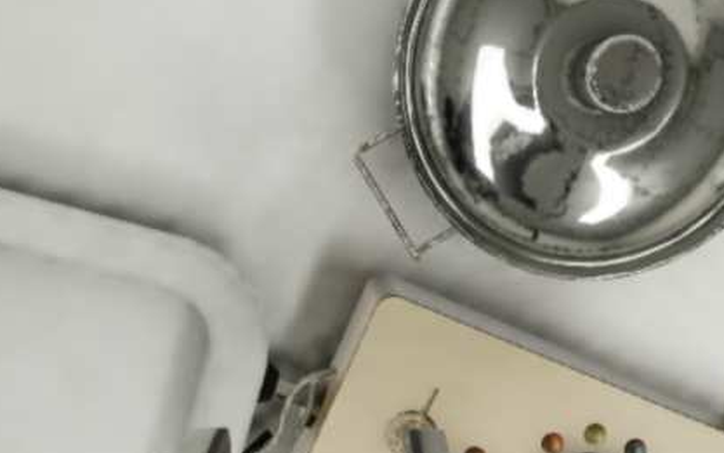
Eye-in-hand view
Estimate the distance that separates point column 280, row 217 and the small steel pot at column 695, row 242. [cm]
11.1
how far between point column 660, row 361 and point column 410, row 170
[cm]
9.6
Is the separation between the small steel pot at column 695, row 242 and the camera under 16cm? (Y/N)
N
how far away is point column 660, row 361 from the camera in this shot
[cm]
27.2
